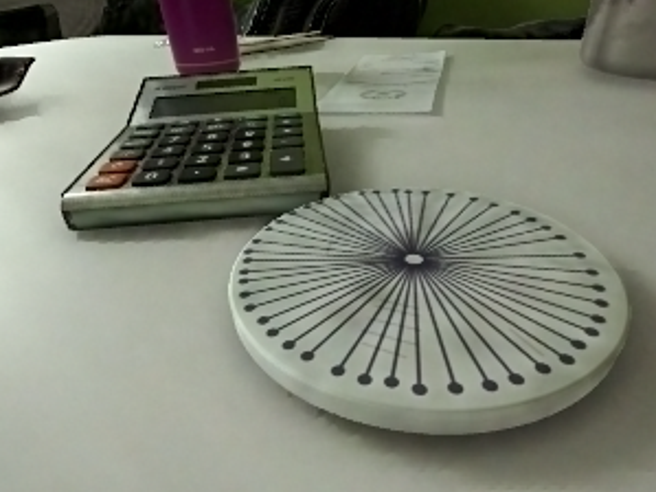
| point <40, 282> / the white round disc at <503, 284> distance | 14.0 cm |
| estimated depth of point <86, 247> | 15.0 cm |
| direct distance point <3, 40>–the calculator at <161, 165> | 157.5 cm |
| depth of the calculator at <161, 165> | 17.6 cm |
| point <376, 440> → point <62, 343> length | 8.6 cm |
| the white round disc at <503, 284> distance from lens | 10.3 cm |
